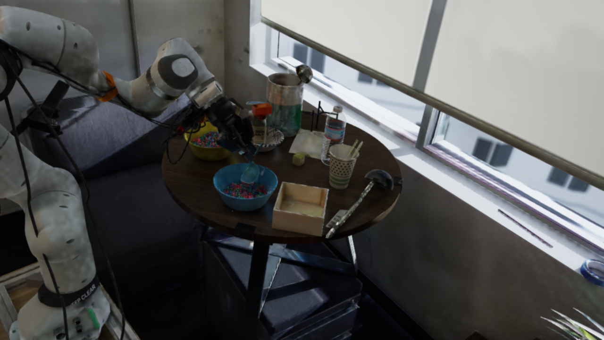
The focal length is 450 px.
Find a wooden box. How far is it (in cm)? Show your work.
Location: (304, 208)
Endpoints: (274, 204), (325, 212)
Apparent span = sqrt((325 - 274)**2 + (212 - 204)**2) = 52 px
True span ~ 13.1 cm
Depth = focal length * true span / apparent span = 450 * 13.1 / 52 = 113.4 cm
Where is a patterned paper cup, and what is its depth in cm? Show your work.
Location: (339, 172)
Endpoints: (343, 144), (343, 188)
Apparent span = 188 - 144 = 44 px
True span ~ 13.3 cm
Depth = focal length * true span / apparent span = 450 * 13.3 / 44 = 136.0 cm
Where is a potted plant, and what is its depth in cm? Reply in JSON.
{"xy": [575, 325], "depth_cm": 116.1}
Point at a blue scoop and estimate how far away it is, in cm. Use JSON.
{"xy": [247, 175], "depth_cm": 121.2}
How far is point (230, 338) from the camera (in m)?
1.833
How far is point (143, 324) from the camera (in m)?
2.087
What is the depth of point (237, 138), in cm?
116.4
